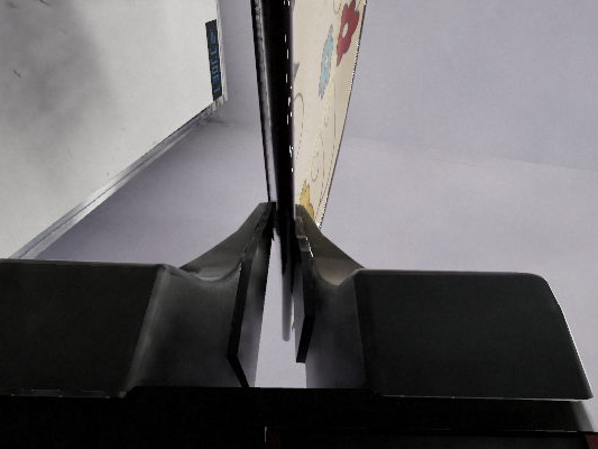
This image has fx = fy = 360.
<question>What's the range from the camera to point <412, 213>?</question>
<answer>Approximately 47.4 cm.</answer>
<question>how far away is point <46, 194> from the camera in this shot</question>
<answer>That's 31.2 cm.</answer>
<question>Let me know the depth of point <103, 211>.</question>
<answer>45.5 cm, roughly.</answer>
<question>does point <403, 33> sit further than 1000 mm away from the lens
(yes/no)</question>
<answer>no</answer>
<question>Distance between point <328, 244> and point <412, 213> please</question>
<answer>39.7 cm or so.</answer>
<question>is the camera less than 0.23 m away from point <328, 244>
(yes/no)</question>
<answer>yes</answer>
